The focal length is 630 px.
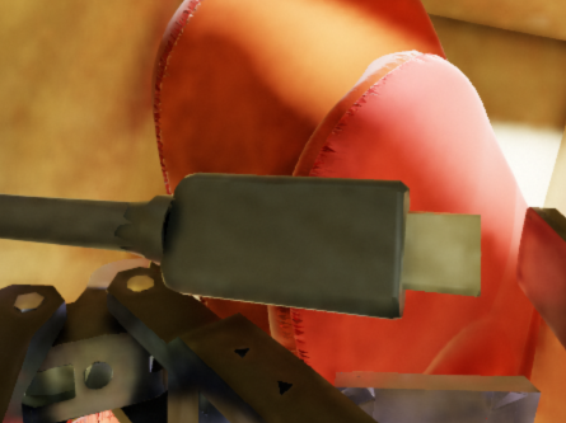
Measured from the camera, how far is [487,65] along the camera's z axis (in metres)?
0.277

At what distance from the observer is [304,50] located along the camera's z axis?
0.570ft

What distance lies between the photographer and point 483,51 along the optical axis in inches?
10.88

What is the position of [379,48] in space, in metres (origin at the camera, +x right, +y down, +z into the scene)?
(0.029, -0.049, 0.185)

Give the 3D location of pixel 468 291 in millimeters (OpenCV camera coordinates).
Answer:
(18, 7, 65)

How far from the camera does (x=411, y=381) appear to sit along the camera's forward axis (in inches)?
4.03

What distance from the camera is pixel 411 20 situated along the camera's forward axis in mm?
188

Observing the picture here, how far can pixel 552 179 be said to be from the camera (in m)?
0.278

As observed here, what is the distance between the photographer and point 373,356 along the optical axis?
170 mm

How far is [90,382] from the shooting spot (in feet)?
0.375

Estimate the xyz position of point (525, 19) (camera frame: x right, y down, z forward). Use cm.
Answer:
(9.8, -7.9, 25.1)

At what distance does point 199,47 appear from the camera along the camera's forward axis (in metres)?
0.164
